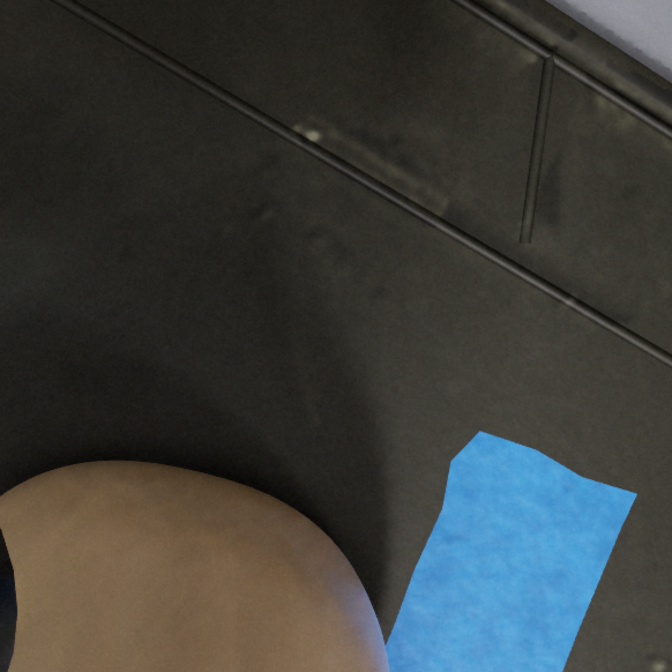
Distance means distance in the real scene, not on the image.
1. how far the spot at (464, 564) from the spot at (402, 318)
48 mm
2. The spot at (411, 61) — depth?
163 mm
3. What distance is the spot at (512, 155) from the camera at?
167 mm
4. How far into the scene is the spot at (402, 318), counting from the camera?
166 mm
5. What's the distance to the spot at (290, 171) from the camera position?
161 mm
